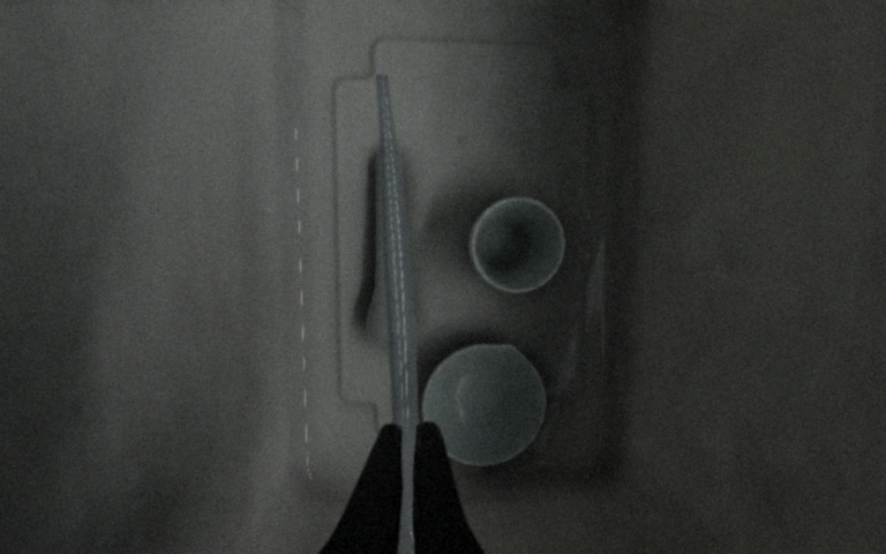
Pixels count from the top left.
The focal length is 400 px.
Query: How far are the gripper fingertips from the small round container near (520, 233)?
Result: 14.5 cm
